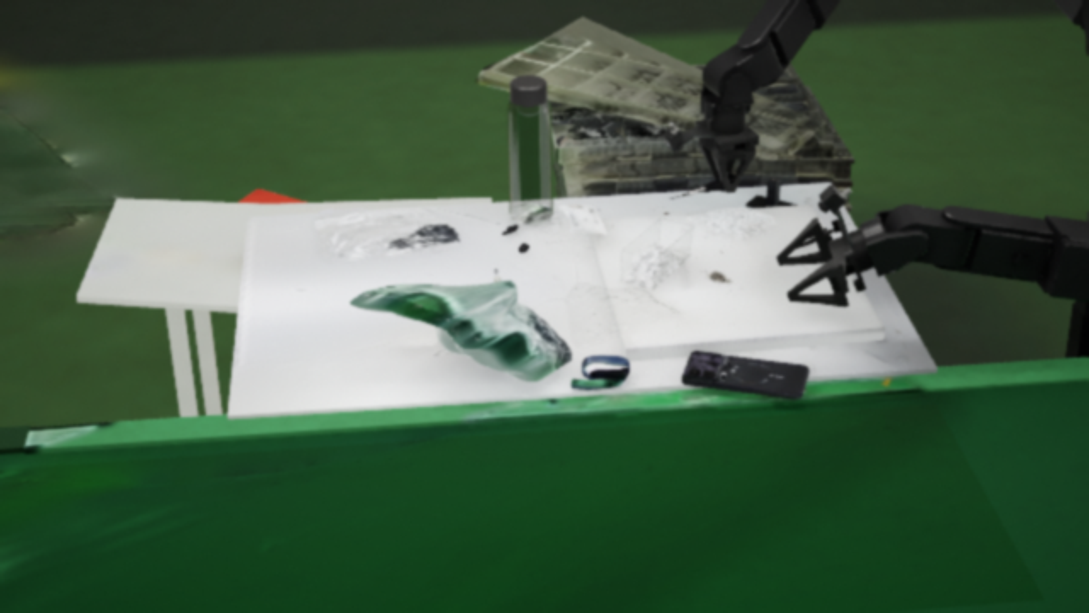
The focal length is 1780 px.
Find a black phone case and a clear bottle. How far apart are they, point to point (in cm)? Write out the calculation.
Black phone case: at (715, 373), depth ≈ 240.6 cm
Clear bottle: at (536, 131), depth ≈ 275.3 cm
Difference in the image plane ≈ 43.5 cm
Depth difference = 275.3 - 240.6 = 34.7 cm
Straight-line distance = √(difference in the image plane² + depth difference²) = √(43.5² + 34.7²) = 55.6 cm
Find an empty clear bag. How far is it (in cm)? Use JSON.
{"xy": [599, 322], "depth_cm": 249.5}
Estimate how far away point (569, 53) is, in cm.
321.2
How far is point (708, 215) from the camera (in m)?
2.799
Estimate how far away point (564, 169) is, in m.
2.923
